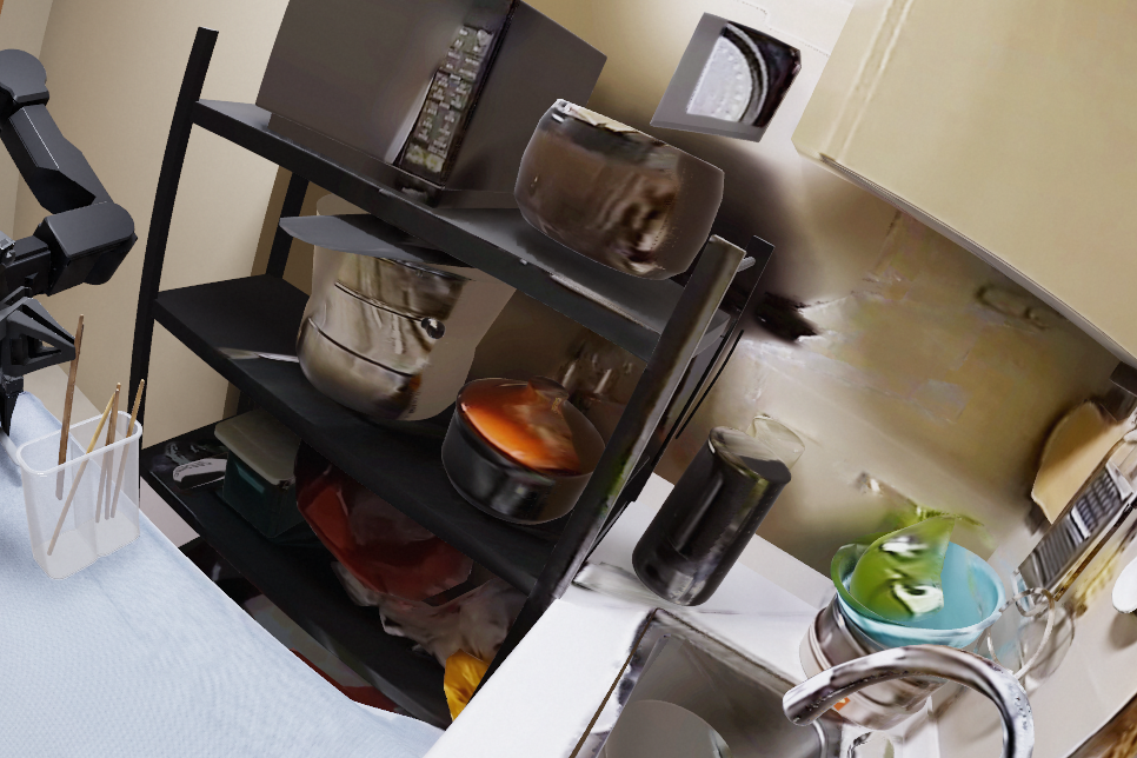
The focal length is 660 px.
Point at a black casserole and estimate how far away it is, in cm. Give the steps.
Pixel: (542, 456)
Endpoints: (485, 511), (552, 379)
Size in pixels = √((552 − 485)² + (511 − 379)²) = 148 px
Physical size ≈ 22.1 cm
Depth = focal length × physical size / size in pixels = 660 × 22.1 / 148 = 98.6 cm
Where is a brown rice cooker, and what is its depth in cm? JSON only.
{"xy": [657, 227], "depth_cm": 74.1}
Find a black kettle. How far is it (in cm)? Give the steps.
Pixel: (669, 546)
Endpoints: (657, 595), (760, 441)
Size in pixels = √((760 − 657)² + (595 − 441)²) = 185 px
Physical size ≈ 28.0 cm
Depth = focal length × physical size / size in pixels = 660 × 28.0 / 185 = 99.9 cm
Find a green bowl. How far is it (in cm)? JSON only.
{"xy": [910, 580], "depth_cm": 82.6}
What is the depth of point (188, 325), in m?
1.09
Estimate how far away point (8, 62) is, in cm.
73.4
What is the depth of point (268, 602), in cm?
159.2
